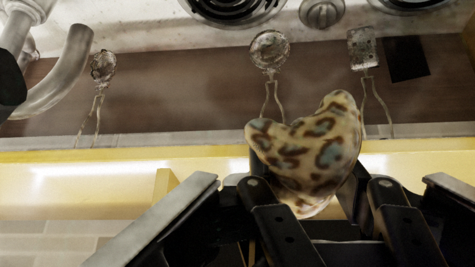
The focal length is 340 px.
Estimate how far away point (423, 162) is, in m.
0.202
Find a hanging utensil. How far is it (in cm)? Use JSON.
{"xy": [266, 46], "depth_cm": 37.5}
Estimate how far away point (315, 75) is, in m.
0.422
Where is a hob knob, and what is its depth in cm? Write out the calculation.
Location: (327, 13)
Opposite edges: (310, 25), (332, 3)
Size in the image = √((332 − 310)² + (25 − 3)²) = 31 px
Physical size ≈ 3.5 cm
Depth = focal length × physical size / size in the image = 340 × 3.5 / 31 = 38.4 cm
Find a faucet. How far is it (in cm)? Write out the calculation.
Location: (66, 77)
Opposite edges: (30, 117), (90, 28)
Size in the image = √((90 − 30)² + (117 − 28)²) = 107 px
Physical size ≈ 8.6 cm
Depth = focal length × physical size / size in the image = 340 × 8.6 / 107 = 27.3 cm
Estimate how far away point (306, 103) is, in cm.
40.3
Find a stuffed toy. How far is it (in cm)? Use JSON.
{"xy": [317, 145], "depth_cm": 12.5}
